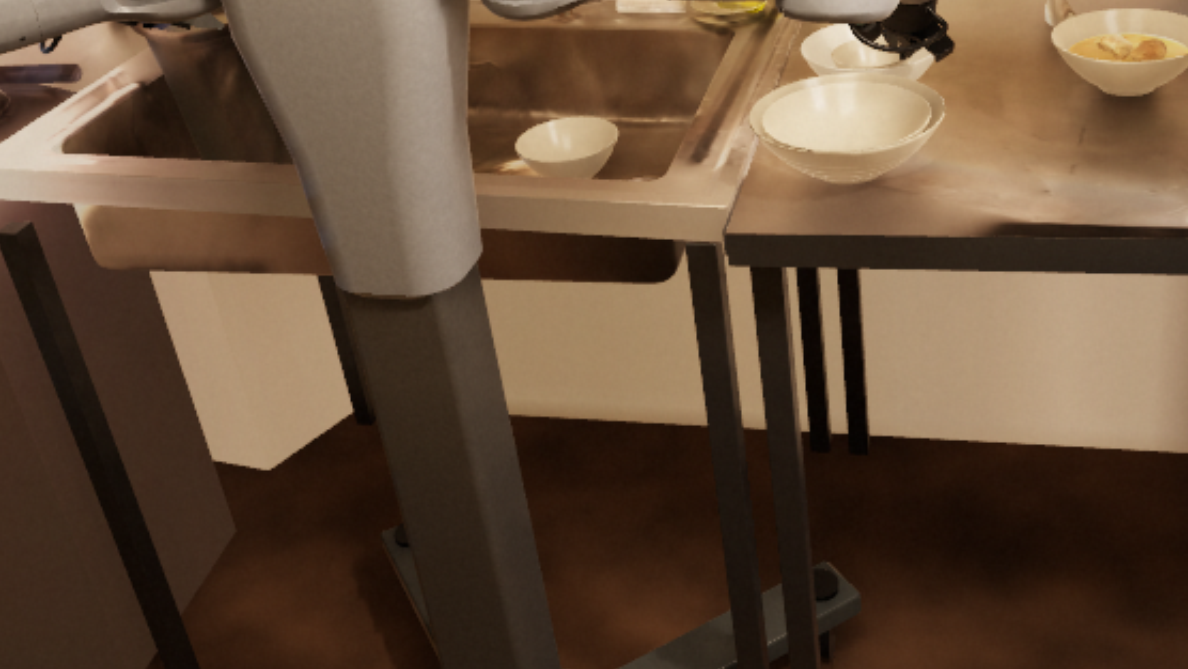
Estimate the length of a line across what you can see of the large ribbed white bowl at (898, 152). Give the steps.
Real span ≈ 20.2 cm
Edge pixels: (749, 128), (937, 128)
Span in the image = 937 - 749 = 188 px
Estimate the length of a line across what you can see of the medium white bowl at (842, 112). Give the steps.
Real span ≈ 18.4 cm
Edge pixels: (762, 116), (931, 116)
Span in the image = 931 - 762 = 169 px
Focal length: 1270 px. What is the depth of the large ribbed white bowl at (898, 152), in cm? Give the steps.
Depth = focal length * real span / span in the image = 1270 * 20.2 / 188 = 136.5 cm
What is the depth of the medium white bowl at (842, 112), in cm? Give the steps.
Depth = focal length * real span / span in the image = 1270 * 18.4 / 169 = 138.3 cm
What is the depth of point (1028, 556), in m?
2.044
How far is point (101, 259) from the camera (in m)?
1.749
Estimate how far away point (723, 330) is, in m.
1.441
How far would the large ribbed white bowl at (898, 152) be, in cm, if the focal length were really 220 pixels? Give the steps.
Depth = focal length * real span / span in the image = 220 * 20.2 / 188 = 23.6 cm
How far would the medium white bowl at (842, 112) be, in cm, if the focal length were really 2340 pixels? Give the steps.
Depth = focal length * real span / span in the image = 2340 * 18.4 / 169 = 254.8 cm
